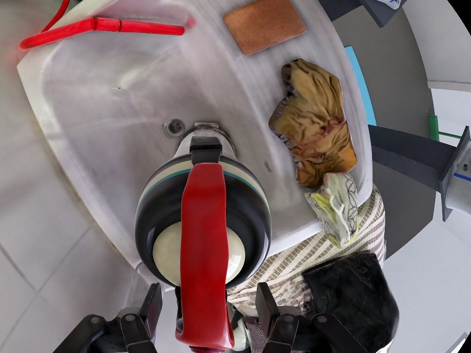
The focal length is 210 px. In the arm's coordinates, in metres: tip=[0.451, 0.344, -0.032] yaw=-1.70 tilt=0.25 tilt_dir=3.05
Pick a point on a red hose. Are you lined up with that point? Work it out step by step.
Red hose: at (81, 25)
Spot straight below the gripper: (208, 275)
Offset right in the image ≈ -0.167 m
Offset up in the image ≈ 0.255 m
Image right, in the arm's axes = (cos(yaw), sin(yaw)) = (cos(-1.70), sin(-1.70)) = (-0.129, -0.992)
Image up, in the arm's axes = (-sin(yaw), cos(yaw)) = (0.992, -0.129)
Move = offset right × image right + offset up × image up = -0.167 × (-0.129, -0.992) + 0.255 × (0.992, -0.129) = (0.275, 0.133) m
Goal = tip + move = (0.451, 0.344) + (0.275, 0.133) = (0.726, 0.477) m
Distance to move = √(0.275² + 0.133²) = 0.305 m
Lined up (within 0.02 m)? 0.305 ≥ 0.02, so no
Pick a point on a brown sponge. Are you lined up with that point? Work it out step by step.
Brown sponge: at (258, 23)
Spot straight below the gripper: (208, 275)
Offset right in the image ≈ 0.071 m
Offset up in the image ≈ 0.251 m
Image right, in the arm's axes = (cos(yaw), sin(yaw)) = (cos(-1.70), sin(-1.70)) = (-0.129, -0.992)
Image up, in the arm's axes = (-sin(yaw), cos(yaw)) = (0.992, -0.129)
Move = offset right × image right + offset up × image up = 0.071 × (-0.129, -0.992) + 0.251 × (0.992, -0.129) = (0.240, -0.103) m
Goal = tip + move = (0.451, 0.344) + (0.240, -0.103) = (0.691, 0.241) m
Distance to move = √(0.240² + (-0.103)²) = 0.261 m
Lined up (within 0.02 m)? 0.261 ≥ 0.02, so no
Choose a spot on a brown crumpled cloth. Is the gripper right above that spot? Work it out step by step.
Brown crumpled cloth: at (311, 102)
Spot straight below the gripper: (208, 275)
Offset right in the image ≈ 0.142 m
Offset up in the image ≈ 0.139 m
Image right, in the arm's axes = (cos(yaw), sin(yaw)) = (cos(-1.70), sin(-1.70)) = (-0.129, -0.992)
Image up, in the arm's axes = (-sin(yaw), cos(yaw)) = (0.992, -0.129)
Move = offset right × image right + offset up × image up = 0.142 × (-0.129, -0.992) + 0.139 × (0.992, -0.129) = (0.120, -0.159) m
Goal = tip + move = (0.451, 0.344) + (0.120, -0.159) = (0.571, 0.185) m
Distance to move = √(0.120² + (-0.159)²) = 0.199 m
Lined up (within 0.02 m)? 0.199 ≥ 0.02, so no
